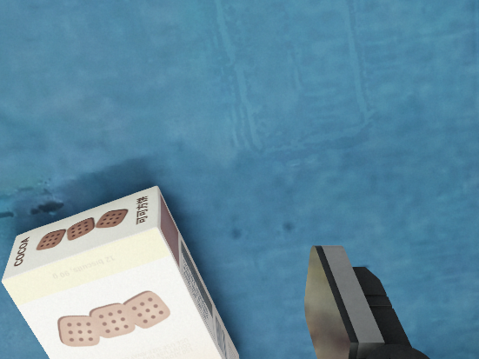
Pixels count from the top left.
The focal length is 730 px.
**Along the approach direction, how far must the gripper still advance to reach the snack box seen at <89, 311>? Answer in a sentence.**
Depth-wise, along the approach, the snack box seen at <89, 311> lies in front of the fingers by 19.6 cm.

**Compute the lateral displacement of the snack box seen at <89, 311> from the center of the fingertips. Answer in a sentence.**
The horizontal offset in the image from the tool tip to the snack box seen at <89, 311> is 3.1 cm to the left.

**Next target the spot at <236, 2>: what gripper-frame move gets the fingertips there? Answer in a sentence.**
The TCP reaches the spot at <236, 2> after a tool-frame translation of 5.2 cm to the right, 0.4 cm up and 24.1 cm forward.

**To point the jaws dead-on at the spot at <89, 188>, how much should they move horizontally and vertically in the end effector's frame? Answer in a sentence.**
Aligning the claw with the spot at <89, 188> in the gripper's own frame takes 3.3 cm to the left and 11.3 cm down.

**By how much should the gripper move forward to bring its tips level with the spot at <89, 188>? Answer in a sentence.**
Moving straight along its axis, the tool tip reaches the level of the spot at <89, 188> after 24.4 cm.

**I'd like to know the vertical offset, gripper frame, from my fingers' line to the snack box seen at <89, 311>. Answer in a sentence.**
In the eye-in-hand camera, the up/down gap between the gripper's aim and the snack box seen at <89, 311> is 17.1 cm down.

